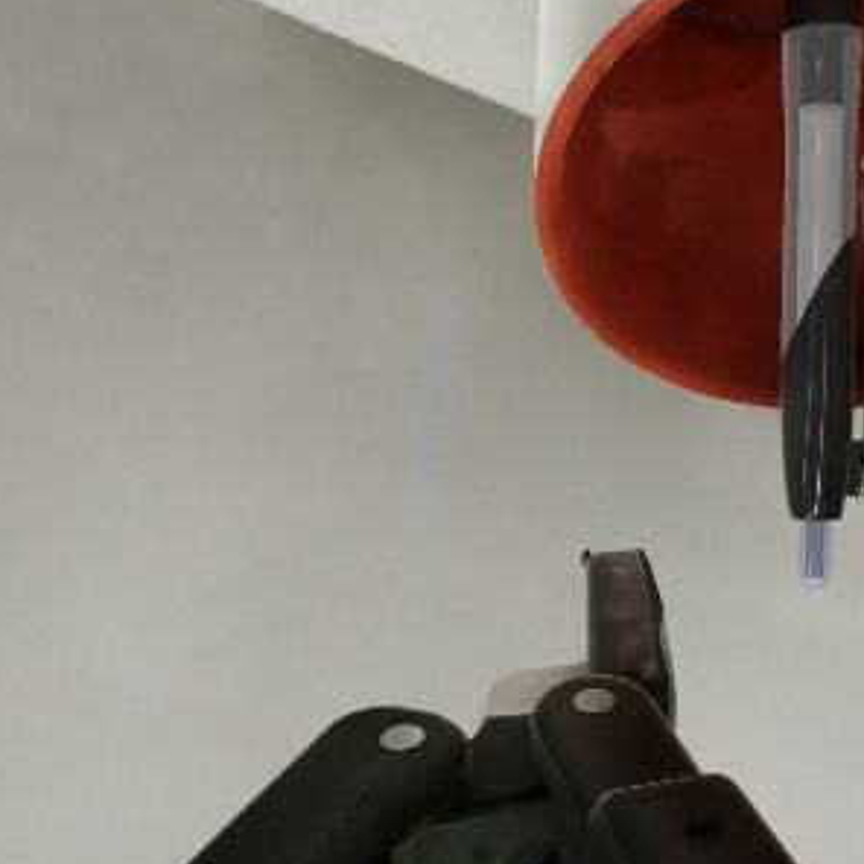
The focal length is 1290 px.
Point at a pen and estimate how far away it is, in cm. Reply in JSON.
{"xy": [818, 445], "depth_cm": 18.5}
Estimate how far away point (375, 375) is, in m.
0.308
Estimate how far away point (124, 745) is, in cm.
23.6
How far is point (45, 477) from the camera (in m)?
0.256
